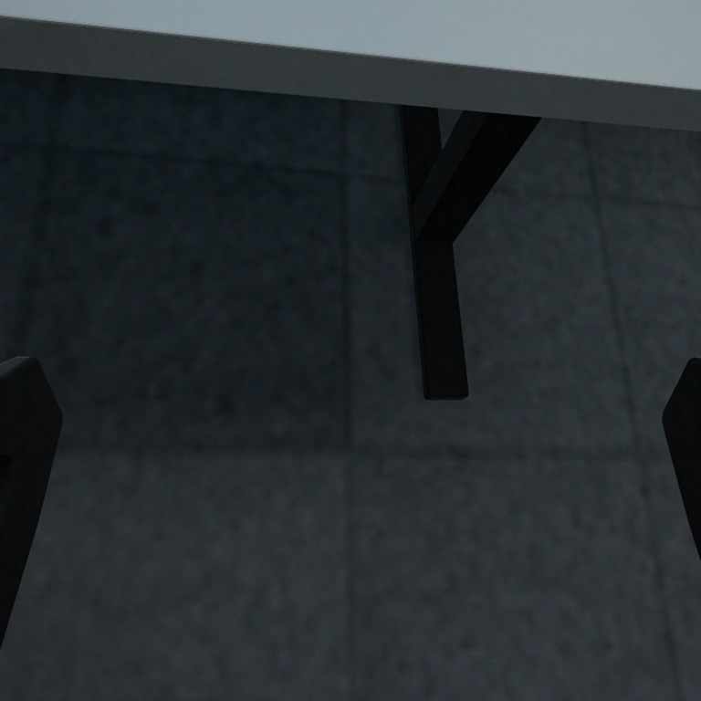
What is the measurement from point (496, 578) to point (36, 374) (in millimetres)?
924

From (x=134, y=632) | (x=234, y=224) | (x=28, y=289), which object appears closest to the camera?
(x=134, y=632)

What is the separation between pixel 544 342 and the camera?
104.6cm

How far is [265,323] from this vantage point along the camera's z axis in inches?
37.95

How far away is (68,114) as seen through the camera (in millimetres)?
1018

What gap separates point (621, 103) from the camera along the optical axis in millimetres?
254

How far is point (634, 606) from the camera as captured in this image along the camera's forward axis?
92.8 centimetres

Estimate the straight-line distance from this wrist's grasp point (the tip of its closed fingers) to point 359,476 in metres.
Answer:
0.841

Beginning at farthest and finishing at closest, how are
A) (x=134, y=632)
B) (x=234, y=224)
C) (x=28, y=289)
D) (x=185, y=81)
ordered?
(x=234, y=224)
(x=28, y=289)
(x=134, y=632)
(x=185, y=81)

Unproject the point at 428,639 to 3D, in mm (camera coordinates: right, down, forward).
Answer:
(113, 419, 859)

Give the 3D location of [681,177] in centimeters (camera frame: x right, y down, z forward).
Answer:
(68.4, -35.8, 122.6)

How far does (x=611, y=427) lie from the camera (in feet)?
3.339

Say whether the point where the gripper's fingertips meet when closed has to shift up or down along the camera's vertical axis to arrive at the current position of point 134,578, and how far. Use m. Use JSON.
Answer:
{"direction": "down", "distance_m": 0.308}

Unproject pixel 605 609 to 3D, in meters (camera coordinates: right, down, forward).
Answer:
(0.395, 0.401, 0.919)

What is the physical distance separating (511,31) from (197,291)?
30.99 inches

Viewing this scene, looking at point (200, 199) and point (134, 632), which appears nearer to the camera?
point (134, 632)

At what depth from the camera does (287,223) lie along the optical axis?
3.375ft

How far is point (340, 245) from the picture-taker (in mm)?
1034

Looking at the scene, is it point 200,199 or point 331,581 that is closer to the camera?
point 331,581

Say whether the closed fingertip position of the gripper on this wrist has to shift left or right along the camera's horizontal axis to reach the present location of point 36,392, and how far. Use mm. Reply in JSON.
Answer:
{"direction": "left", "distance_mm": 50}

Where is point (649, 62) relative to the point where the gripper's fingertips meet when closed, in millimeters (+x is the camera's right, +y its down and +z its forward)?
(123, -126, 153)

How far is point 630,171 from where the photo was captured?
3.957ft

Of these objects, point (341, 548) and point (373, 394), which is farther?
point (373, 394)

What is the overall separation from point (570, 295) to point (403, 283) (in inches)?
12.45

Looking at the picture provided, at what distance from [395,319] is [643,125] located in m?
0.744

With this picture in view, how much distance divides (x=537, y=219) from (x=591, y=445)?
43.2 centimetres

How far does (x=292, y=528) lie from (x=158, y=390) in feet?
0.950
